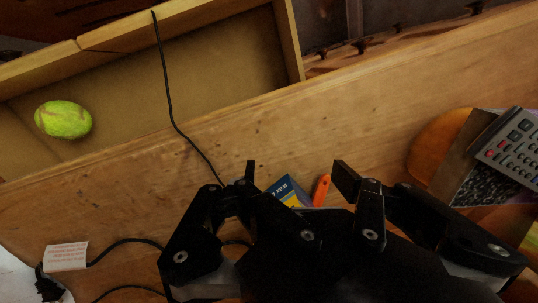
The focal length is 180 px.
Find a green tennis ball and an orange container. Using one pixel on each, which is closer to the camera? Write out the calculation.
Green tennis ball: at (68, 120), depth ≈ 27.5 cm
Orange container: at (430, 157), depth ≈ 22.9 cm
Compare the depths: 22.9 < 27.5
Closer: orange container
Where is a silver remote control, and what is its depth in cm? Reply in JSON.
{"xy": [533, 148], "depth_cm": 16.6}
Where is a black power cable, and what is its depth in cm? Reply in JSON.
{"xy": [75, 261], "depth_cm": 27.1}
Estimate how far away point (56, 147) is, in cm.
34.3
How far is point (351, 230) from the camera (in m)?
0.08
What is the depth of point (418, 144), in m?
0.25
